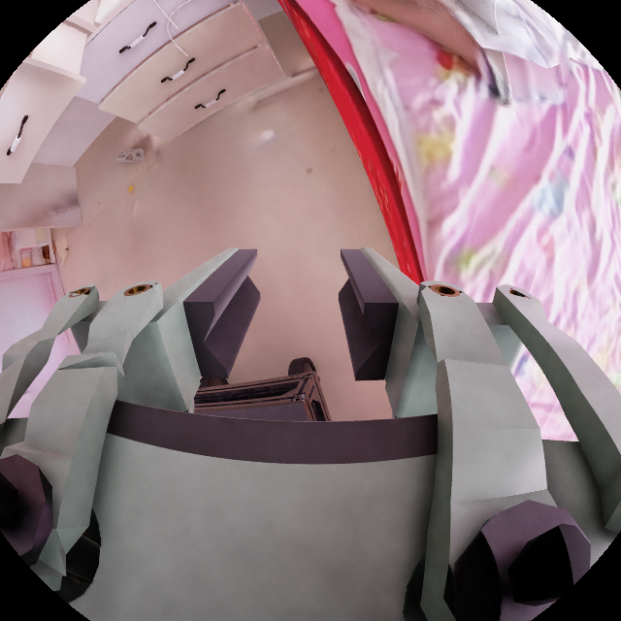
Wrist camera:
**Roughly how far is point column 442, row 336 from point column 248, row 30 in the actual scene? Answer in a sentence.**
Point column 442, row 336 and point column 248, row 30 sit about 77.4 centimetres from each other.

**Roughly how far is point column 382, row 285 from point column 527, row 484 in the actual scene? Answer in a sentence.**
Point column 382, row 285 and point column 527, row 484 sit about 5.4 centimetres from each other.

**Roughly how far is point column 308, row 459 from point column 212, row 340 in the actual scene? Answer in a sentence.**
Point column 308, row 459 and point column 212, row 340 sit about 4.8 centimetres from each other.

